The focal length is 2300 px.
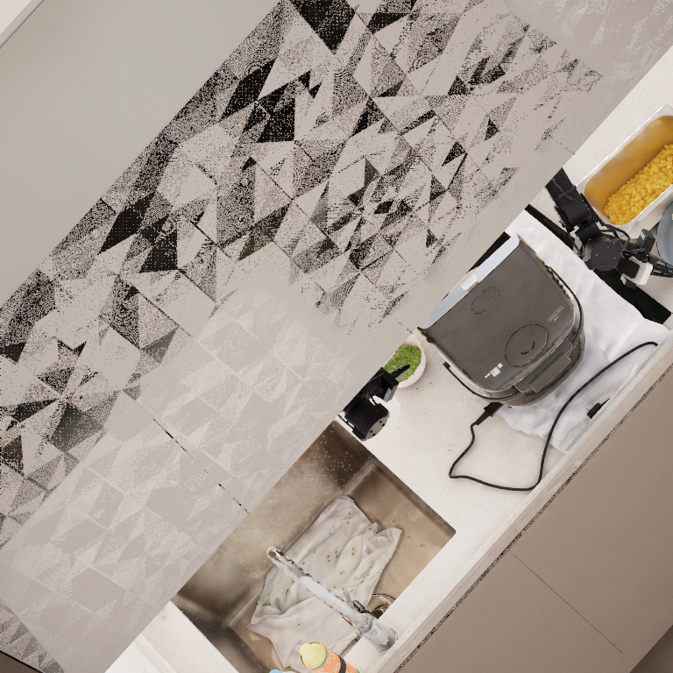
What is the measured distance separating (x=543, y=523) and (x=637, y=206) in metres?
0.659

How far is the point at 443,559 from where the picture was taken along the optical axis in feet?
14.586

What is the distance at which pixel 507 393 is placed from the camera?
436.8 centimetres

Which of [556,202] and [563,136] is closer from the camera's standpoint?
[563,136]

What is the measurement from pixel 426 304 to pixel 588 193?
2.889 ft

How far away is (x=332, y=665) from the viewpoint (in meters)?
4.281

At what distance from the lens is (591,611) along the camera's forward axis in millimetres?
4792

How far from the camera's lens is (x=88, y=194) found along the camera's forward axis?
313.4cm

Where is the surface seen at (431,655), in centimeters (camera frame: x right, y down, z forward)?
(18.4, 61.9, 445.5)

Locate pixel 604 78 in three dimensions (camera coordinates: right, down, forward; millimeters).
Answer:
(434, -419, 3729)

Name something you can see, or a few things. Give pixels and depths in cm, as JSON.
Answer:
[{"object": "black rice cooker", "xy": [512, 345], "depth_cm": 421.7}, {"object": "faucet", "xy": [379, 640], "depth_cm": 436.6}]

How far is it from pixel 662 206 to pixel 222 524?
1.246 metres

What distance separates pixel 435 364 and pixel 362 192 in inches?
30.05

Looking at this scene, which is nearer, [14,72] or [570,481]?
[14,72]

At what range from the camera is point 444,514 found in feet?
14.710

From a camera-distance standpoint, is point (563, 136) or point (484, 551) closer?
point (563, 136)

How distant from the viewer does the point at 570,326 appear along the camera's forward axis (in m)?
4.273

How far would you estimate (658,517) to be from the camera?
4.744m
